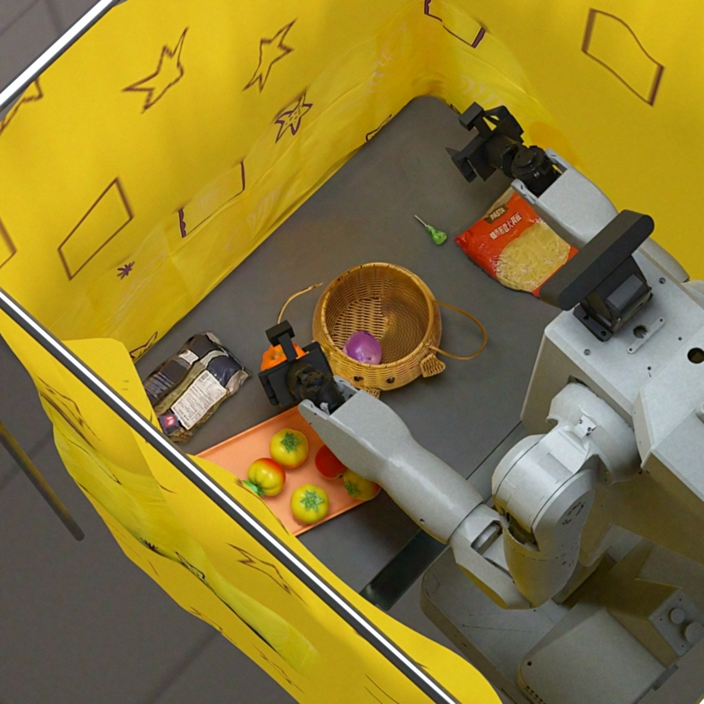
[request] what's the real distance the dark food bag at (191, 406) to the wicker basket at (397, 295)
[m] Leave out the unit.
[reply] 0.45
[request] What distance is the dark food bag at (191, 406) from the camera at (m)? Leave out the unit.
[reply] 3.16
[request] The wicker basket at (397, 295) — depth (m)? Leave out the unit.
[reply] 3.27
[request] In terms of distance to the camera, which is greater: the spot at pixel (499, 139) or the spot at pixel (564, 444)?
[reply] spot at pixel (499, 139)
